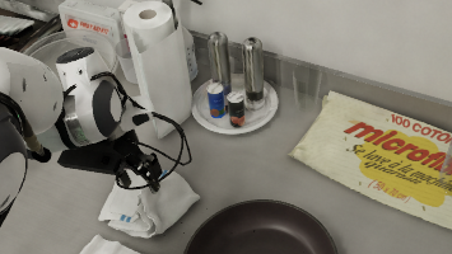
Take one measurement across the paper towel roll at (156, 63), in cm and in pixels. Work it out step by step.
True size ≈ 13.3 cm
Edge pixels: (135, 69), (185, 57)
Apparent size = √((185 - 135)² + (69 - 57)²) = 51 px
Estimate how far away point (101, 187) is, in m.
1.346
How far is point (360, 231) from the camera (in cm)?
126.5
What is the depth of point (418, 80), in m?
1.422
